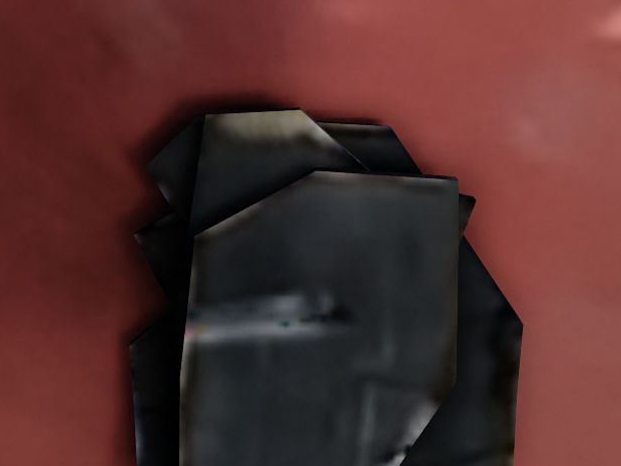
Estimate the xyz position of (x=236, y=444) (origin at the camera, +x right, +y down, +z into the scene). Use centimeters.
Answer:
(-1.4, 4.0, 14.6)

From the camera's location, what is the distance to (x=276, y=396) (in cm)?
14.2

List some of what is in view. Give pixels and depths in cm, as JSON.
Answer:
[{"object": "small dark scrap", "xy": [299, 437], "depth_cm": 14.6}]

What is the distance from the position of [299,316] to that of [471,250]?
34mm

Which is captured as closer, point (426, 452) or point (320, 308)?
point (320, 308)

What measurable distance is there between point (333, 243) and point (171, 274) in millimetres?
32

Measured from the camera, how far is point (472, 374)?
154 millimetres

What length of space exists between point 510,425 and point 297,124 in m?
0.08

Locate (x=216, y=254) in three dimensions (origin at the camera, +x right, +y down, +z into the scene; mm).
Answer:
(-16, 4, 132)

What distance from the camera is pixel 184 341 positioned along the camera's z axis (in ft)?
0.45

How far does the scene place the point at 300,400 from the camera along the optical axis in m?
0.14

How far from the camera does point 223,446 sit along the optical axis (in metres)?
0.15

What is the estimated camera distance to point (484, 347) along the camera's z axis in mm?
152

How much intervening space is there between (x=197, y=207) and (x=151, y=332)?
3.0cm

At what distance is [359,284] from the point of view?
135mm

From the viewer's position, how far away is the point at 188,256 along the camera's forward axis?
0.443ft

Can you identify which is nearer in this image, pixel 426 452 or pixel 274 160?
pixel 274 160
